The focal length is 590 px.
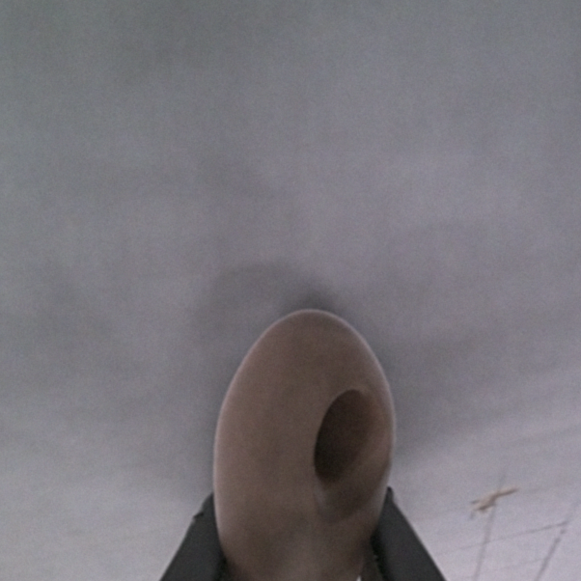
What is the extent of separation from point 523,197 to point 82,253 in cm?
4.8

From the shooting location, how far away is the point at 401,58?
51 mm

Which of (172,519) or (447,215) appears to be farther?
(172,519)

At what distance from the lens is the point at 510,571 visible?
6.36 inches

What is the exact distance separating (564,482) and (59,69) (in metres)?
0.12

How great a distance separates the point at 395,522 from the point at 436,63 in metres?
0.06

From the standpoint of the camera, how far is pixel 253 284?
0.07 metres

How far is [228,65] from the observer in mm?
49

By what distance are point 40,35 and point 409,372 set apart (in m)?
0.06

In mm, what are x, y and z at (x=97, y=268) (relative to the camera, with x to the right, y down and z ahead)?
(-20, -2, 61)

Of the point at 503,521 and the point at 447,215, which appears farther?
the point at 503,521

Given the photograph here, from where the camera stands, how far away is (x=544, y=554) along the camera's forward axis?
0.16 meters

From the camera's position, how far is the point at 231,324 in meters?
0.07

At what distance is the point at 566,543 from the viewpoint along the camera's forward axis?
0.15m

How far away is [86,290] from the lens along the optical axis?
2.49 inches

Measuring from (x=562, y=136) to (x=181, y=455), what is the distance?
6.7 centimetres

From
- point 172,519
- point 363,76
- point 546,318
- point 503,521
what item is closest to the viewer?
point 363,76

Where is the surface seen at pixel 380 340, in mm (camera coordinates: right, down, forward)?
(12, 7, 79)

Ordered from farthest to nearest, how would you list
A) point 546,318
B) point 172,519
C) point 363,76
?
1. point 172,519
2. point 546,318
3. point 363,76

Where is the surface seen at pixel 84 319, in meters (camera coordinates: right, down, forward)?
(-0.023, 0.003, 0.066)

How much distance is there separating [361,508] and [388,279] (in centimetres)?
2.7

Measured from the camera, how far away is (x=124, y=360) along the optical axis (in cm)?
7.2

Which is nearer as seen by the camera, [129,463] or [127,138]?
[127,138]
